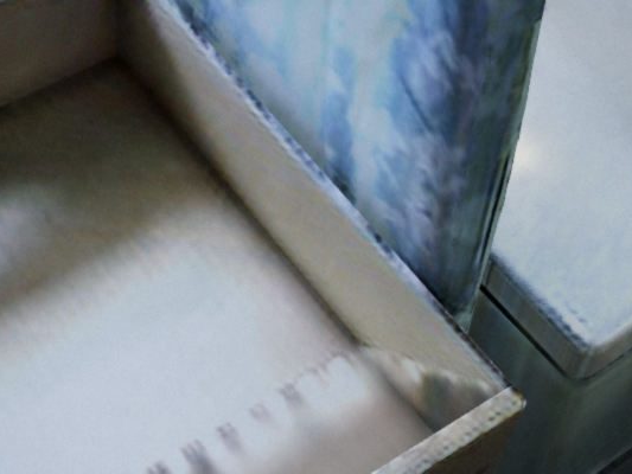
Query: Camera-to-point x=7, y=217 range? Answer in a sentence.
Result: Point x=7, y=217 sits about 778 millimeters away.
Query: What distance is point x=108, y=352 from the camera at? Tell me briefly.
Result: Estimated at 738 millimeters.
Query: What's the camera depth reading for point x=158, y=140? Answer in a sentence.
Result: Point x=158, y=140 sits about 818 millimeters away.
Query: Guess how far point x=357, y=241 is from the lens. Tell me briefly.
Result: 700 millimeters, roughly.
Query: How far is point x=7, y=217 located from point x=357, y=241? Tell me briefly.
Result: 203 millimeters or so.
Query: How far is point x=579, y=461 from where the picture was taken? Tell me briefly.
Result: Roughly 905 millimeters from the viewpoint.
Query: Please determine how far apart point x=158, y=140 and point x=19, y=469 are. Answer in a sentence.
Result: It comes to 214 millimeters.
Query: How far is point x=108, y=352 away from point x=579, y=461? Tell me briefly.
Result: Around 329 millimeters.
